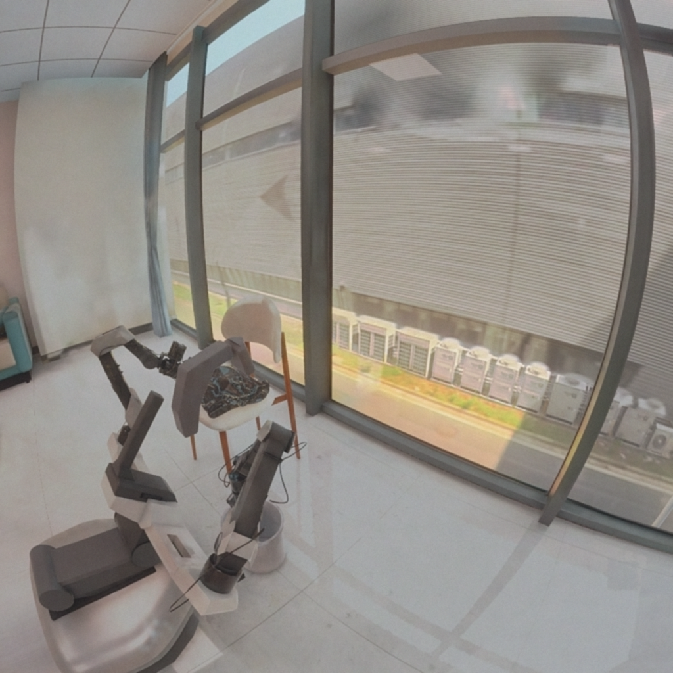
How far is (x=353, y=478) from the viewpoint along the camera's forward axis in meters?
1.530

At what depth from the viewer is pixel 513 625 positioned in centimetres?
73.0

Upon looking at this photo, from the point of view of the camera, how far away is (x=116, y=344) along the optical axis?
0.924 metres

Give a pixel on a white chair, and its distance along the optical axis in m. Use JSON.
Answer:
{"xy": [255, 327], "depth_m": 1.532}

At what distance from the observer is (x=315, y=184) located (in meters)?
1.567

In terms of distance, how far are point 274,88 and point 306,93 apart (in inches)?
16.39

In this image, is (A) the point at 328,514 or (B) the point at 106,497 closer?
(B) the point at 106,497

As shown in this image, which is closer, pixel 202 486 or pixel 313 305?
pixel 202 486

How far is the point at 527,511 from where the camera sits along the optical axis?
4.048ft

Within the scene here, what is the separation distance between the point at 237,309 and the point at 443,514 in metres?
1.356

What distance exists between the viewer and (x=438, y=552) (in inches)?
43.28

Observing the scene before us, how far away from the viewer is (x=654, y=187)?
23.95 inches

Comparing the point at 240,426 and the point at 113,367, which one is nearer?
the point at 113,367

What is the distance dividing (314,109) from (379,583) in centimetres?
213.0

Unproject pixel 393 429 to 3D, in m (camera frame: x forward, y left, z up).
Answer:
(1.815, -0.323, -0.528)

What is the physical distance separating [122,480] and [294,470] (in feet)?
3.345

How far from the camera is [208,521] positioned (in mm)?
1226

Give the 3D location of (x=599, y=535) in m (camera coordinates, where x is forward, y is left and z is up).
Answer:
(0.997, -1.221, -0.924)
